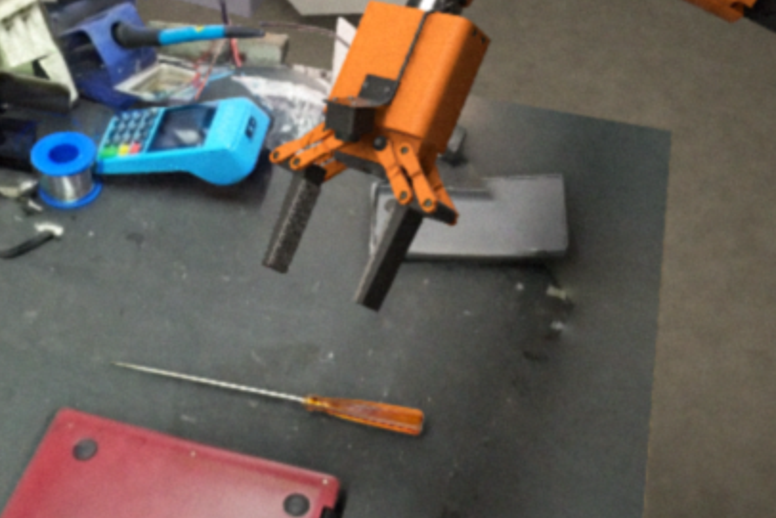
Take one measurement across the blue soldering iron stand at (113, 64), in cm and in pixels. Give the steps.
Real size ~ 9.8 cm
Endpoints: (91, 14), (131, 106)
Apparent size = sqrt((131 - 91)**2 + (106 - 14)**2) = 100 px
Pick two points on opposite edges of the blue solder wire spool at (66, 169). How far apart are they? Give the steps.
Real size ~ 7.2 cm
Endpoints: (60, 132), (73, 208)
Apparent size = sqrt((73 - 60)**2 + (208 - 132)**2) = 77 px
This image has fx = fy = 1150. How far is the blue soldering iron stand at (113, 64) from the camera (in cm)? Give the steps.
Depth = focal length * real size / apparent size = 1150 * 9.8 / 100 = 112.7 cm
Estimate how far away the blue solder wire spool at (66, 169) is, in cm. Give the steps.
Depth = focal length * real size / apparent size = 1150 * 7.2 / 77 = 107.5 cm
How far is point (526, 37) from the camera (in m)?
2.48
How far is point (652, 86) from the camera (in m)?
2.36
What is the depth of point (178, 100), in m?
1.14
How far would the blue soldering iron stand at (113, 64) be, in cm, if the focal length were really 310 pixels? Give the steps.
Depth = focal length * real size / apparent size = 310 * 9.8 / 100 = 30.4 cm
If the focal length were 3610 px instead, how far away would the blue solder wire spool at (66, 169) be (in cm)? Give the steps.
Depth = focal length * real size / apparent size = 3610 * 7.2 / 77 = 337.6 cm
